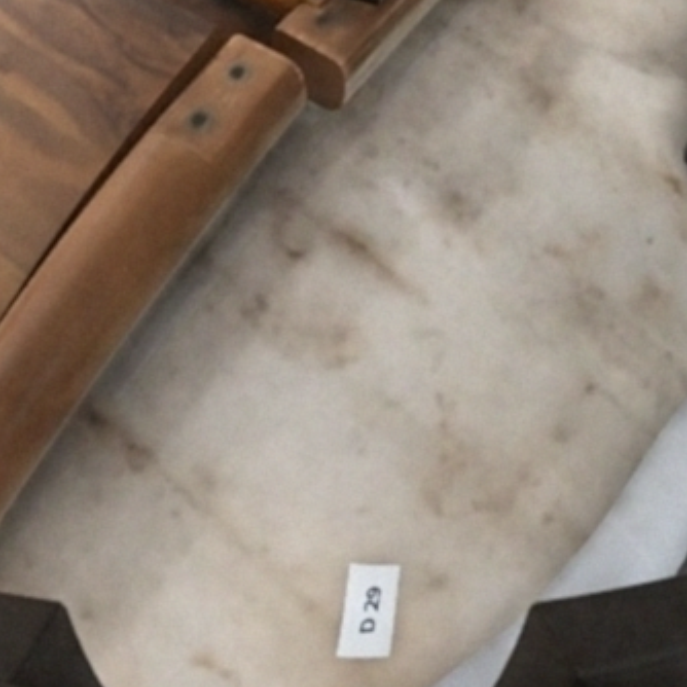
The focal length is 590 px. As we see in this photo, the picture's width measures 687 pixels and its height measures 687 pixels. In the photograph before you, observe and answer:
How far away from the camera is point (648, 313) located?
9.31 inches

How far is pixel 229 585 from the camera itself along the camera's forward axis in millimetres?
210

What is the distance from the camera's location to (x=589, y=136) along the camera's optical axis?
251 mm

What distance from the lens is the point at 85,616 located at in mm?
203

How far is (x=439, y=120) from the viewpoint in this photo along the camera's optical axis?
0.813ft

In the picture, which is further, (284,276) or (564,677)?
(284,276)

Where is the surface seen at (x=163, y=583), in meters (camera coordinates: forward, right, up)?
(0.208, -0.067, -0.093)

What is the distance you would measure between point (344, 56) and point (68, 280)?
0.130 metres

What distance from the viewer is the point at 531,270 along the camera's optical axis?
0.778ft

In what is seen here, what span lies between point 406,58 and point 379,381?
149 millimetres

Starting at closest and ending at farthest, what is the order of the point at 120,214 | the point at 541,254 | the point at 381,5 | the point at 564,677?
the point at 564,677
the point at 120,214
the point at 381,5
the point at 541,254

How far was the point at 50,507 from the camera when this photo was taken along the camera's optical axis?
0.690 feet

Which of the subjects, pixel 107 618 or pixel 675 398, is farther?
pixel 675 398

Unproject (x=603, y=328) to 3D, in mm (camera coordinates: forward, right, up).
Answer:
(234, 110, 5)

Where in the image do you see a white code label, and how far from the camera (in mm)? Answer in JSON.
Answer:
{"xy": [375, 597], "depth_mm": 208}

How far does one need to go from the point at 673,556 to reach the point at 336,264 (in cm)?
16.9

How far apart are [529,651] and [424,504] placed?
178 mm

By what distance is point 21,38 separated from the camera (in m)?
0.198
